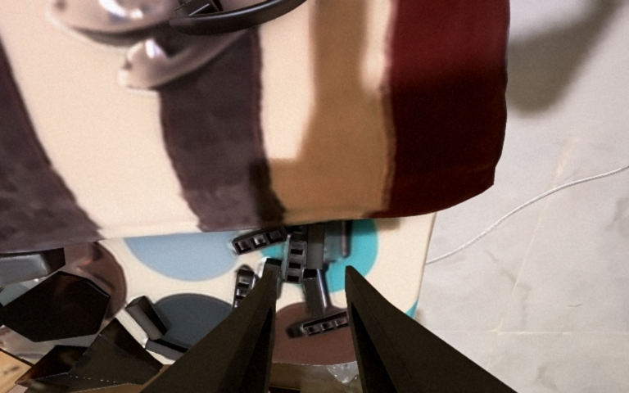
Question: Which has the lower depth value, the point at <76, 223> or the point at <145, 42>?
Answer: the point at <145, 42>

Question: Which has the lower depth value, the black rectangular block near <314, 229> or the point at <442, 187>?
Answer: the point at <442, 187>

Question: Which has the lower depth value, the point at <61, 157> or the point at <39, 24>?
Answer: the point at <39, 24>

Question: please estimate depth for the point at <59, 137>
Answer: 5.5 in

